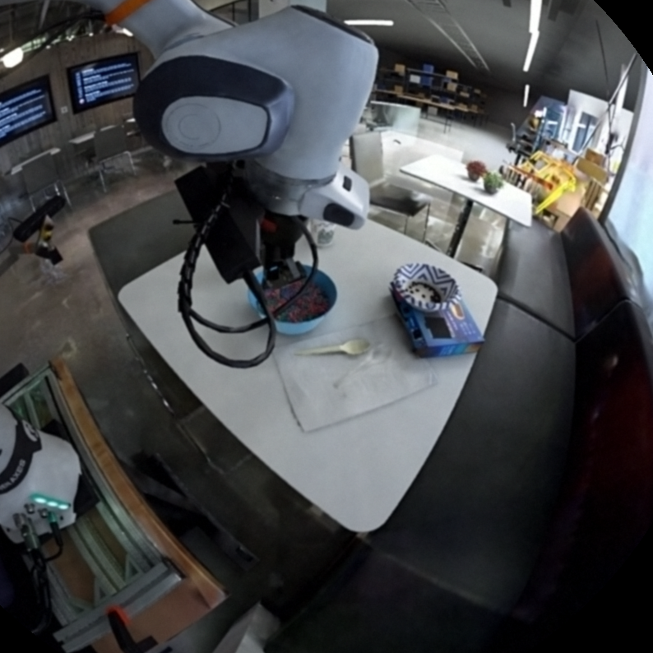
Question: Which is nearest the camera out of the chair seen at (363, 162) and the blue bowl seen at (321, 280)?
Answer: the blue bowl

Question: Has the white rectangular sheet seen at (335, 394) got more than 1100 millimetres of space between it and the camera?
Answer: no

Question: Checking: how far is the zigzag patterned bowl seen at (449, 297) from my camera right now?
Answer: 596 millimetres

